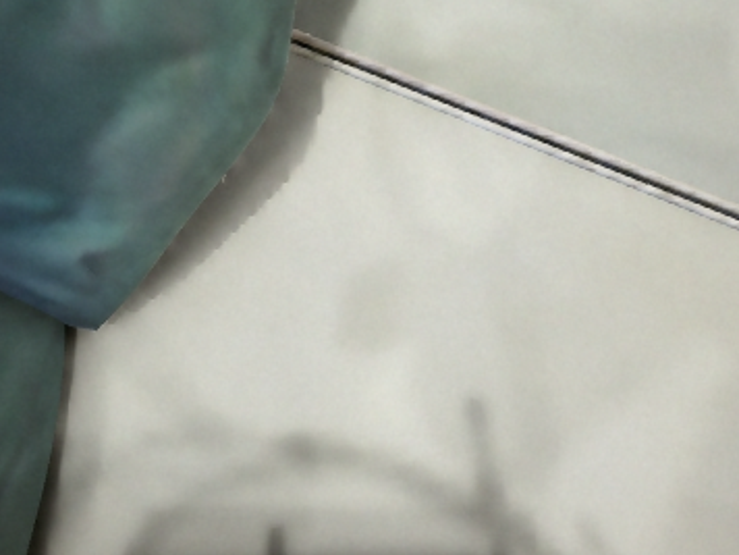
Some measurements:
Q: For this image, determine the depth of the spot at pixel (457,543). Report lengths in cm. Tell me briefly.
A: About 18.4 centimetres.
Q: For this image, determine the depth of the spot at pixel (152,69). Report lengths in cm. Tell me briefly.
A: About 14.6 centimetres.
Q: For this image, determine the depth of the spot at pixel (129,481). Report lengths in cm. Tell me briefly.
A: About 20.5 centimetres.
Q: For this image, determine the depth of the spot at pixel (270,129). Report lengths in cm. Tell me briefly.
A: About 24.1 centimetres.
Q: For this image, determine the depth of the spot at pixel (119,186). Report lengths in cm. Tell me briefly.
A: About 16.2 centimetres.
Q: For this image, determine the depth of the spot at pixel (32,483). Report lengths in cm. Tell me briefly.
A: About 19.3 centimetres.
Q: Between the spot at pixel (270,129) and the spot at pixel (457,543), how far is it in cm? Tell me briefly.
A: Roughly 22.5 centimetres.
